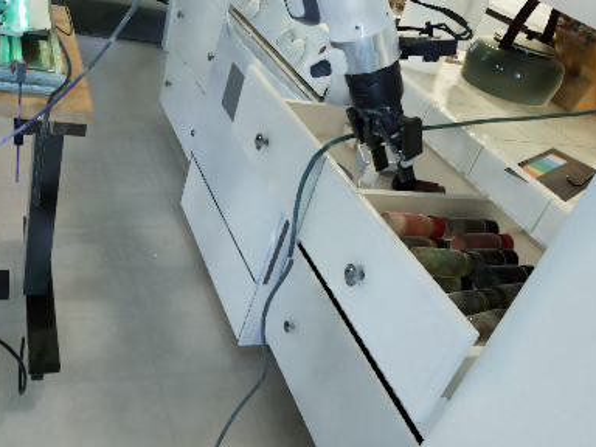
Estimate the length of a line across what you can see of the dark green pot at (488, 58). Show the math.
Actual size ≈ 17.0 cm
Opposite edges: (499, 37), (547, 103)
Size in pixels = sqrt((547 - 499)^2 + (103 - 37)^2) = 82 px
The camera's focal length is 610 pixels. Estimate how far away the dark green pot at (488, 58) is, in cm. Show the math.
Depth = focal length * actual size / size in pixels = 610 * 17.0 / 82 = 126.5 cm
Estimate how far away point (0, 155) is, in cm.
234.8
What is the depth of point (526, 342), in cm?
61.6
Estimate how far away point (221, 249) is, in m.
1.905
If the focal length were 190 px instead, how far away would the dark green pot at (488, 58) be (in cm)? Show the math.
Depth = focal length * actual size / size in pixels = 190 * 17.0 / 82 = 39.4 cm
